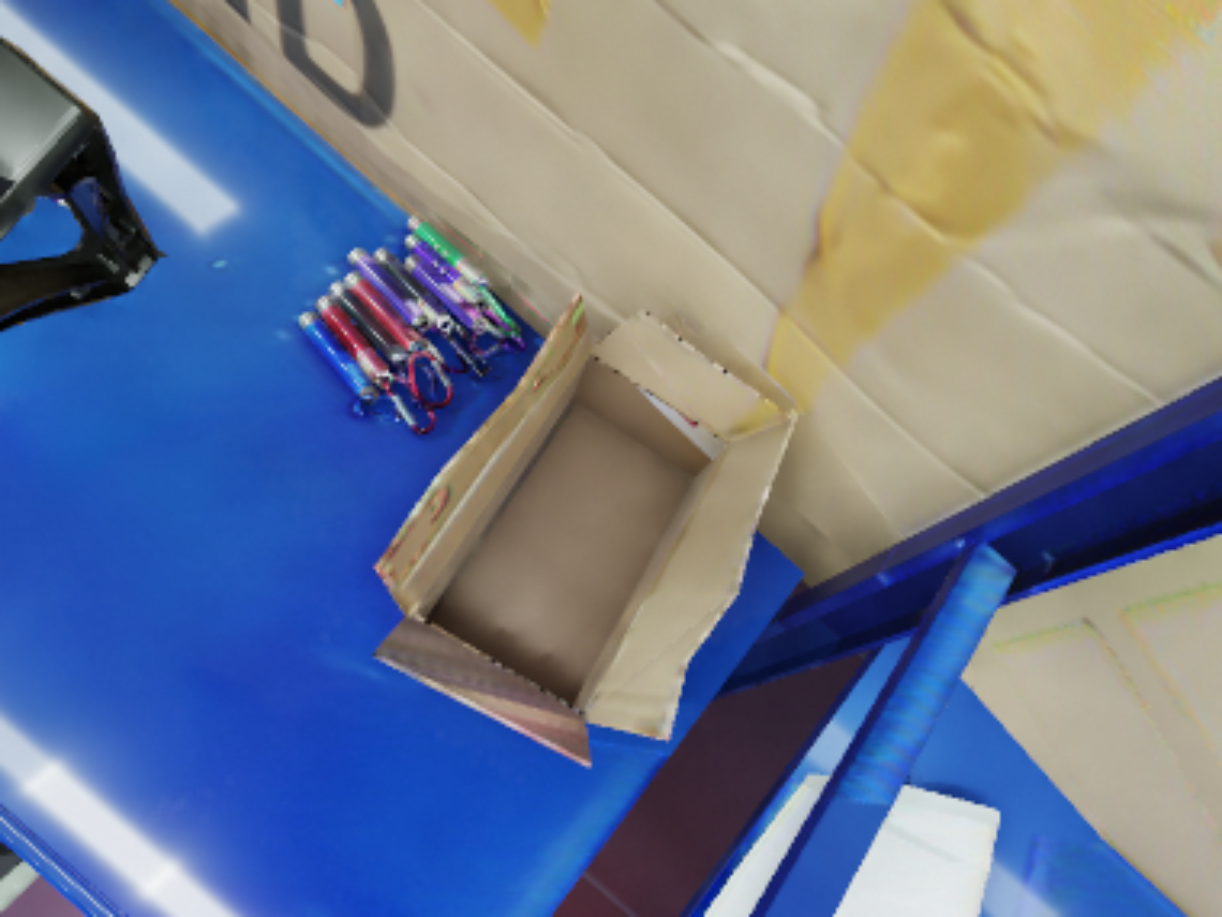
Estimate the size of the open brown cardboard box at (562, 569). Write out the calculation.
Real span ≈ 22.9 cm
Opposite edges: (488, 715), (681, 339)
Apparent span = √((681 - 488)² + (715 - 339)²) = 423 px
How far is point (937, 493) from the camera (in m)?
0.470
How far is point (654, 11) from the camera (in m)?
0.354
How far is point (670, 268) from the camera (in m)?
0.482
